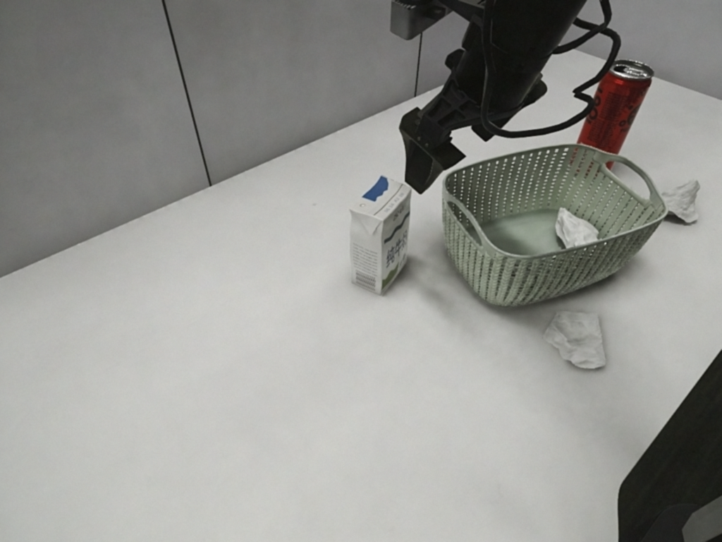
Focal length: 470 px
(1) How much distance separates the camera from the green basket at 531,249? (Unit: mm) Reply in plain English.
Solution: 564mm, roughly.
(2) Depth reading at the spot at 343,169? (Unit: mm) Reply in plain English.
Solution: I'd say 681mm.
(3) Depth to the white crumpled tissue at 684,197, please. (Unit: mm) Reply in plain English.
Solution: 597mm from the camera.
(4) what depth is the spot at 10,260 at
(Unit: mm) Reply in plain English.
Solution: Maybe 532mm.
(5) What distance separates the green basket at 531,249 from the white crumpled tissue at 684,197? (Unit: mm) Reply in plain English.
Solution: The distance is about 220mm.
